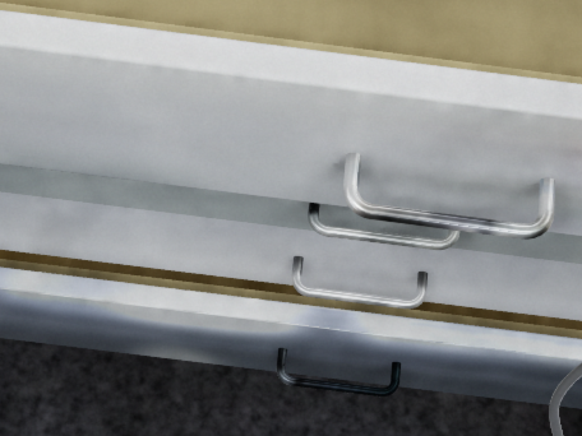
The camera's distance to point (407,407) is greater than its distance to point (153,314) by 23 centimetres.
The depth of point (536,55) is 86 centimetres.
For point (40,321) versus point (77,42), closer to the camera is point (77,42).
The depth of point (116,338) is 136 centimetres.
The distance from the camera to point (447,344) comes out to 128 centimetres.
